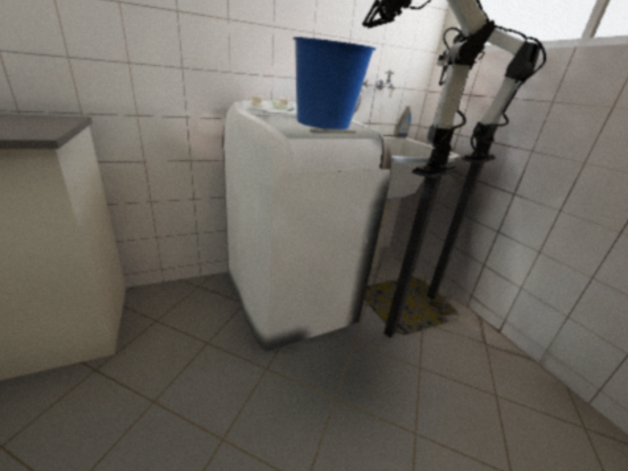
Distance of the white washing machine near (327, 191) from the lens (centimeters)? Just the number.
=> 106.3
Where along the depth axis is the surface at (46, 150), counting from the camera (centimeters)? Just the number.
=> 83.5
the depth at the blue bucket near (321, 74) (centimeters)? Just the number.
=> 96.4
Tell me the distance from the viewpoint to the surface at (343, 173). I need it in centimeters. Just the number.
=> 106.1
